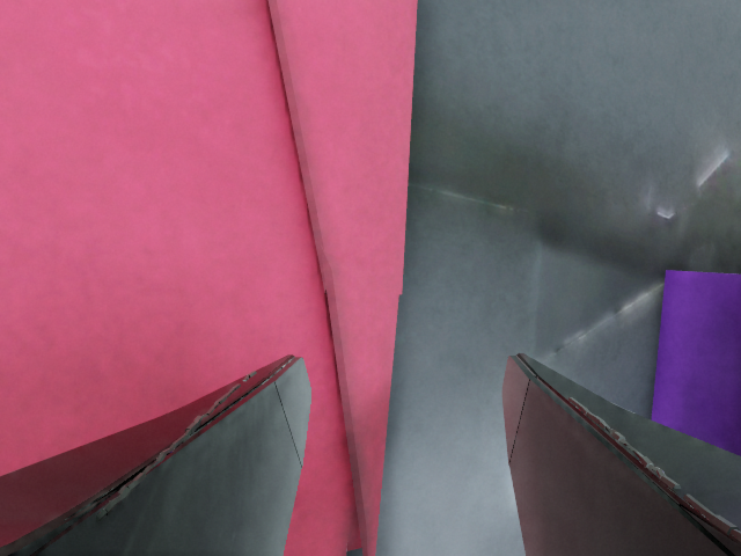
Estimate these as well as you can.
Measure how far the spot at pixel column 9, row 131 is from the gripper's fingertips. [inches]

Approx. 3.6 inches

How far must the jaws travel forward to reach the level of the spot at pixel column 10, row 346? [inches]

Approx. 0.5 inches

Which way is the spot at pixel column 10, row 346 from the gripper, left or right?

Left

